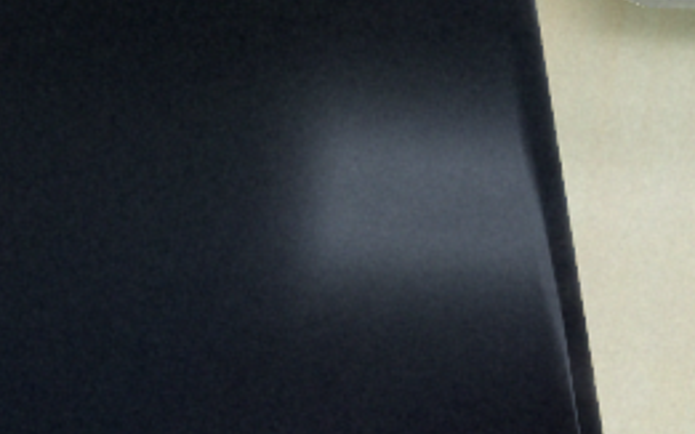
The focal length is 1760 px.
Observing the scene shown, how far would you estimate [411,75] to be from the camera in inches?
6.27

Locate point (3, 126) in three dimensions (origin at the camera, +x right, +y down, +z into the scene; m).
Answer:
(-0.030, -0.008, 0.153)

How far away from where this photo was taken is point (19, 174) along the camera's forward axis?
0.150 metres

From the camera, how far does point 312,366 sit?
0.464 ft

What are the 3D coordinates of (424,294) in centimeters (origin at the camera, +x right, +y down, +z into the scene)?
(0.6, 0.6, 14.6)

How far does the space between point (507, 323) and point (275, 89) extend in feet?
0.100

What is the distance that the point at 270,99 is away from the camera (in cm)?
15.7

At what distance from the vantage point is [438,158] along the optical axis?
0.506 feet

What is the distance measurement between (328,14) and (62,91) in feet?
0.085

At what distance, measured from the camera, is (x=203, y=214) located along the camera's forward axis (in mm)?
149

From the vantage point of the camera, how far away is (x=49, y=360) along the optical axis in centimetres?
14.0

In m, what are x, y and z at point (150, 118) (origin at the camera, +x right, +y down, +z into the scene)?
(-0.017, -0.009, 0.154)

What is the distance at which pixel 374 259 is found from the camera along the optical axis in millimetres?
148

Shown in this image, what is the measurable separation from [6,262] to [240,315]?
2.0 centimetres

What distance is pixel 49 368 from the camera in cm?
13.9
